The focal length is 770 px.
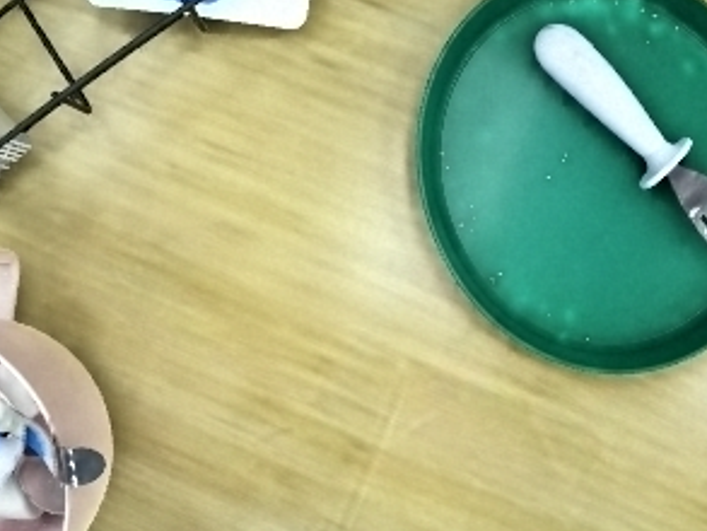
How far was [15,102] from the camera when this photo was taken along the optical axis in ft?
1.140

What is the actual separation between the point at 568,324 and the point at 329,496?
13.6cm

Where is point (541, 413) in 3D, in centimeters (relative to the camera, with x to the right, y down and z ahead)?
(8.9, 6.8, 35.1)

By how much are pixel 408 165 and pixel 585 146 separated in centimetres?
8.3

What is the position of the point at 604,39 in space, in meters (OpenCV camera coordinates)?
(0.121, -0.106, 0.345)

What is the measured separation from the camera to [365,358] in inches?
13.79

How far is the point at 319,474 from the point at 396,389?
2.10 inches

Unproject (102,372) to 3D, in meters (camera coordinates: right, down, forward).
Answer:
(-0.118, 0.051, 0.349)

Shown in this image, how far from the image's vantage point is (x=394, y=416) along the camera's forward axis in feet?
1.151

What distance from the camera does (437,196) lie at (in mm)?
344

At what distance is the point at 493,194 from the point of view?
1.133 feet

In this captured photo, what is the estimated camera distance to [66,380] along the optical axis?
11.46 inches

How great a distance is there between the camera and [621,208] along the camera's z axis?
1.136ft

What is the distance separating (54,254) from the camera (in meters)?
0.348

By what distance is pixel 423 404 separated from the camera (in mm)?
351

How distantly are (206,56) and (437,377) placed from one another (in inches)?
7.19
